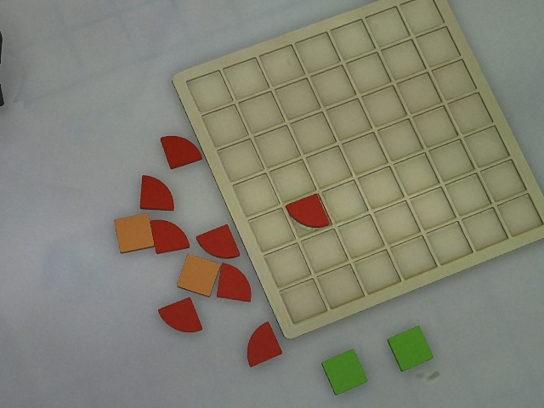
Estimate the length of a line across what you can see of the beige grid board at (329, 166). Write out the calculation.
Actual size ≈ 21.7 cm
Edge pixels: (227, 208), (496, 100)
Apparent size = sqrt((496 - 227)^2 + (208 - 100)^2) = 290 px
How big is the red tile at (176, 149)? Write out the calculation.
Actual size ≈ 2.2 cm
Edge pixels: (164, 154), (193, 144)
Apparent size = sqrt((193 - 164)^2 + (154 - 144)^2) = 31 px
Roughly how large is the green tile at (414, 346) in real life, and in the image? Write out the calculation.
Actual size ≈ 2.6 cm
Edge pixels: (393, 355), (426, 341)
Apparent size = sqrt((426 - 393)^2 + (355 - 341)^2) = 36 px
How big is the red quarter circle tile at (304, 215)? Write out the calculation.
Actual size ≈ 2.3 cm
Edge pixels: (294, 220), (323, 208)
Apparent size = sqrt((323 - 294)^2 + (220 - 208)^2) = 31 px
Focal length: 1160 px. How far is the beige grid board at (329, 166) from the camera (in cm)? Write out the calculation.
Distance from the camera = focal length * actual size / apparent size = 1160 * 21.7 / 290 = 86.8 cm
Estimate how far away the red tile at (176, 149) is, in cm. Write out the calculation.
Distance from the camera = focal length * actual size / apparent size = 1160 * 2.2 / 31 = 82.3 cm
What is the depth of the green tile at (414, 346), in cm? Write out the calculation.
Distance from the camera = focal length * actual size / apparent size = 1160 * 2.6 / 36 = 83.8 cm
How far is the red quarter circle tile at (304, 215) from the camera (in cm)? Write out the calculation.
Distance from the camera = focal length * actual size / apparent size = 1160 * 2.3 / 31 = 86.1 cm
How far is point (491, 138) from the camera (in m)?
0.862
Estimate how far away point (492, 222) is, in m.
0.846
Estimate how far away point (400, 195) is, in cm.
84.8
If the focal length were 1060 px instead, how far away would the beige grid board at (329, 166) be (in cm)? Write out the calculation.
Distance from the camera = focal length * actual size / apparent size = 1060 * 21.7 / 290 = 79.3 cm
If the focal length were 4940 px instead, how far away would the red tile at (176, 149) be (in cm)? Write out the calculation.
Distance from the camera = focal length * actual size / apparent size = 4940 * 2.2 / 31 = 350.6 cm
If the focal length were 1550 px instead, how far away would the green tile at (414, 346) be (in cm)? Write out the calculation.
Distance from the camera = focal length * actual size / apparent size = 1550 * 2.6 / 36 = 111.9 cm
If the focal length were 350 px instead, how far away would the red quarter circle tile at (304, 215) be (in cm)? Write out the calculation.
Distance from the camera = focal length * actual size / apparent size = 350 * 2.3 / 31 = 26.0 cm
